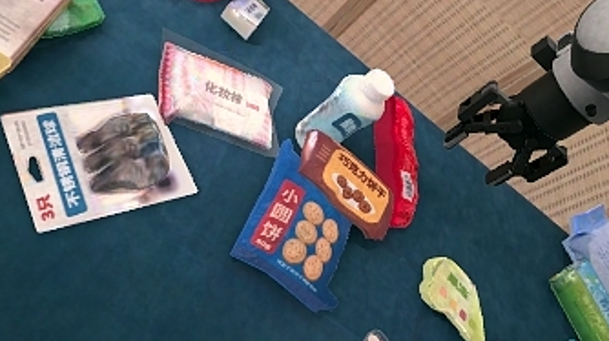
what's the real distance the blue cookie bag at (294, 248) to the blister pack at (101, 154)
Roughly is fine. Tell me briefly.
Roughly 9 inches in a straight line.

How wide must the gripper open to fit around the blister pack at (101, 154)? Roughly is fine. Tell me briefly.
Around 6 inches across.

What's the camera's distance to the blue cookie bag at (294, 248)? Roughly is fine. Tell me briefly.
It's 25 inches away.

I want to know how far the blister pack at (101, 154) is from the camera. Roughly is fine. Tell me briefly.
Estimated at 22 inches.

